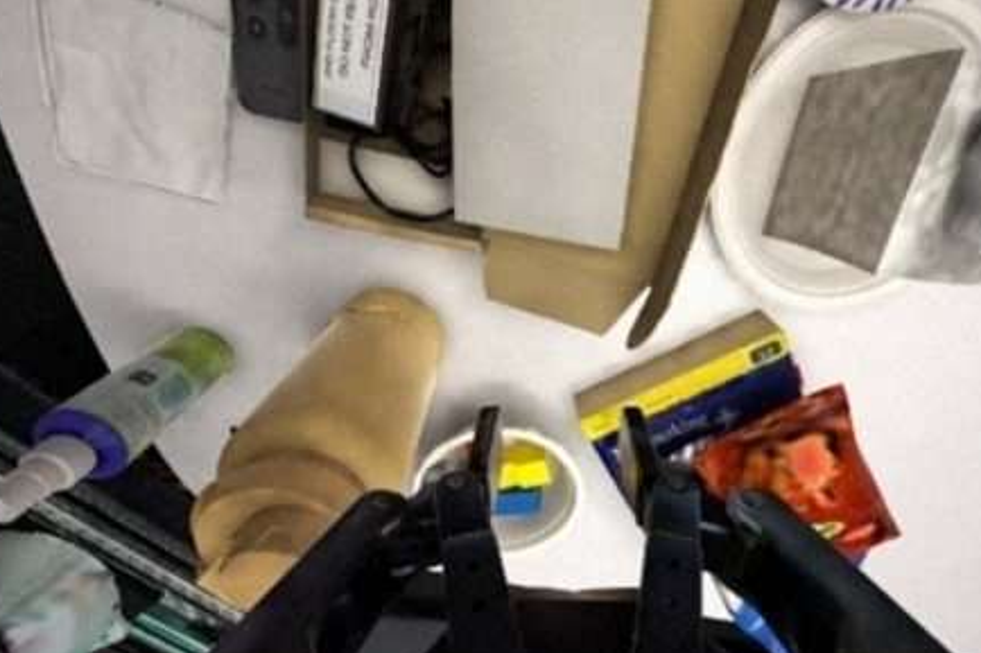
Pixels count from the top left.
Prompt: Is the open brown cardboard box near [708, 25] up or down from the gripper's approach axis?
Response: up

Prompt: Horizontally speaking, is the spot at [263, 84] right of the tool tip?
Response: no

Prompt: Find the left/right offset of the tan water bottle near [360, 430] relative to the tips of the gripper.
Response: left by 96 mm

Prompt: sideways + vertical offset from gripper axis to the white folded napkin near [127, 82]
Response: left by 285 mm, up by 117 mm

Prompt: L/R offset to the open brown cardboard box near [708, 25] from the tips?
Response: right by 84 mm

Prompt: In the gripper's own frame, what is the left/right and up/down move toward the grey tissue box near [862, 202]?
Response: right by 188 mm, up by 51 mm

